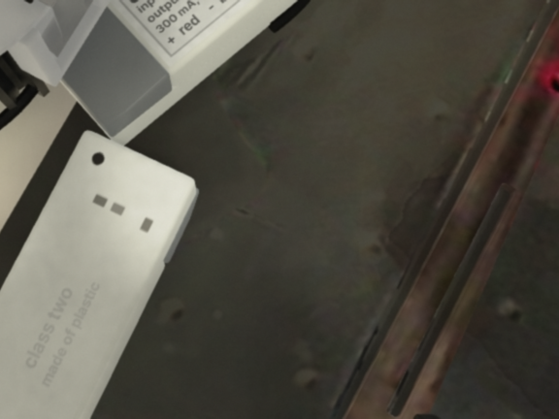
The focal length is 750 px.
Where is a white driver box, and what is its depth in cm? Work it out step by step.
Position in the image: (114, 210)
Edges: (10, 271), (131, 334)
Span in pixels = √((131 - 10)² + (334 - 271)²) = 136 px
True span ≈ 3.2 cm
Depth = focal length × true span / span in pixels = 750 × 3.2 / 136 = 17.6 cm
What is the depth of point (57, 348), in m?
0.170
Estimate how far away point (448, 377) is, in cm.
19.1
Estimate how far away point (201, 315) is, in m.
0.194
